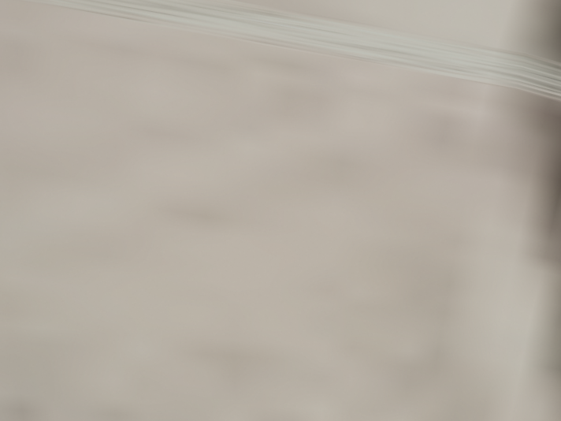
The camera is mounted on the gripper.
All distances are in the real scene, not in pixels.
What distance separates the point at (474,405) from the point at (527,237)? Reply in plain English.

The distance is about 0.9cm.

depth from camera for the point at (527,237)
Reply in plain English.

The point at (527,237) sits about 4.1cm away.

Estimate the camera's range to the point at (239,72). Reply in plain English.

It's about 3.6cm away.

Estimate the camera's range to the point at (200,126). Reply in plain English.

Close to 3.7cm.

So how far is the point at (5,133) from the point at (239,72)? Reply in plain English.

approx 0.8cm

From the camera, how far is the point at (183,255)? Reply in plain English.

Roughly 4.0cm.

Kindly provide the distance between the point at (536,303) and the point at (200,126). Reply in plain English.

Estimated: 1.6cm.

